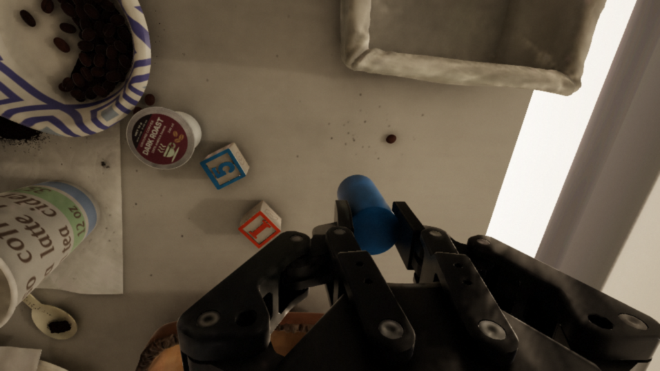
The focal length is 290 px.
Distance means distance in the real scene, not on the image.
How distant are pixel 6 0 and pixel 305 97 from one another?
237mm

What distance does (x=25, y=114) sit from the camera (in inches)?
8.68

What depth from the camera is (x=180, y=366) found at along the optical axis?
33.3cm

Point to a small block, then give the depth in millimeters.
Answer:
(229, 165), 259 millimeters

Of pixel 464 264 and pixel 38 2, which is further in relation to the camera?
pixel 38 2

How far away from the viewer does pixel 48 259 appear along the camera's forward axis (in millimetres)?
214

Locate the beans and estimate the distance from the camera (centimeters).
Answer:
(97,29), 22.5 centimeters

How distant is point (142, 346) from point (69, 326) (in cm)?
7.6

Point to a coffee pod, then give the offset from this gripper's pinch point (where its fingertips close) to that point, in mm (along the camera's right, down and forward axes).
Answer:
(152,143), offset (-163, -52, 57)

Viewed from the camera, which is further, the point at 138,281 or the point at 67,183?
the point at 138,281

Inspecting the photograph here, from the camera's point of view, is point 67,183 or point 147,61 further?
point 67,183

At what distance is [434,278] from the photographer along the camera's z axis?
0.339ft

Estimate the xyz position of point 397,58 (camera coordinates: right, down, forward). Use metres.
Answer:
(0.045, -0.085, 0.195)

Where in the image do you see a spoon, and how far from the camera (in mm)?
(52, 315), 312 mm

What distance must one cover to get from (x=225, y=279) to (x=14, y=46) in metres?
0.295

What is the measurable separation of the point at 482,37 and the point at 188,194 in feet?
1.058

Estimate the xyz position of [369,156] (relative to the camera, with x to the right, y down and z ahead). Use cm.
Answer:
(4.2, -3.1, 30.5)

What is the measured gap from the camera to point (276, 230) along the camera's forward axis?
28.6 cm

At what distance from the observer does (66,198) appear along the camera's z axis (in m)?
0.249

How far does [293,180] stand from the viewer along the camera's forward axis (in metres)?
0.303

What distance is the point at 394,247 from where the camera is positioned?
1.133 feet
